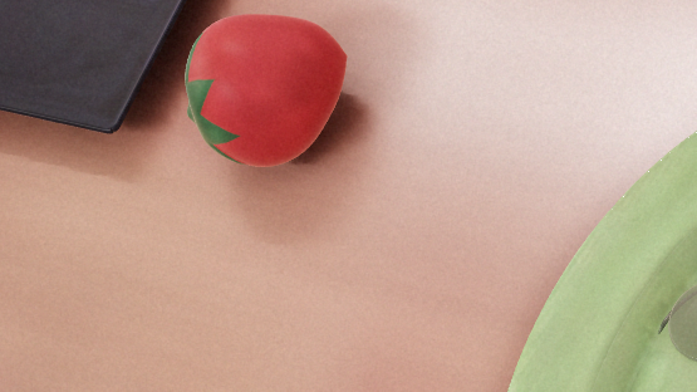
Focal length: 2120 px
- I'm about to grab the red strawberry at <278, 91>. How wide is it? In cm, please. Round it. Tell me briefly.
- Best guess: 5 centimetres.
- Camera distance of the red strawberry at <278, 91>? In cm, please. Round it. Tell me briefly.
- 70 centimetres.
